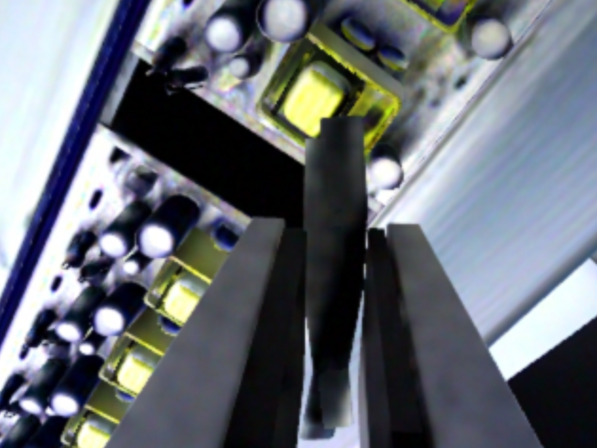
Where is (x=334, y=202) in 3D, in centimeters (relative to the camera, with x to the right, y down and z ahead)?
(0.4, -0.3, 7.1)

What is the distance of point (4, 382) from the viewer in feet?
0.674

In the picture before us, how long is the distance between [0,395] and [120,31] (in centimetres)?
12.6

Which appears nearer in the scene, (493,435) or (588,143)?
(493,435)

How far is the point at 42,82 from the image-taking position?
14.8 cm

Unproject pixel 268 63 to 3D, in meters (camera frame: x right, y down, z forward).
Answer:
(-0.007, -0.037, 0.136)

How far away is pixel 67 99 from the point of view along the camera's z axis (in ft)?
0.487

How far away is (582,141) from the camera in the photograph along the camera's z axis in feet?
0.427

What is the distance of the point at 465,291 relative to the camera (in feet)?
0.506

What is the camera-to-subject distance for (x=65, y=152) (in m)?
0.160

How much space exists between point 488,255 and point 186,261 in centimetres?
7.7

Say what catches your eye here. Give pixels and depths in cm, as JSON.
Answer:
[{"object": "thin dark slab", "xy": [330, 314], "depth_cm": 7.5}]

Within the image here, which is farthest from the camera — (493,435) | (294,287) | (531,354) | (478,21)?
(531,354)

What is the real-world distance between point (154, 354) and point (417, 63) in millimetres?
107

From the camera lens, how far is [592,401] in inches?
32.23

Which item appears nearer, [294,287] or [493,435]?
[493,435]

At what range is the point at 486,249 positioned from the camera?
0.483 feet

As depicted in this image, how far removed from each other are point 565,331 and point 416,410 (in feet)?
1.008
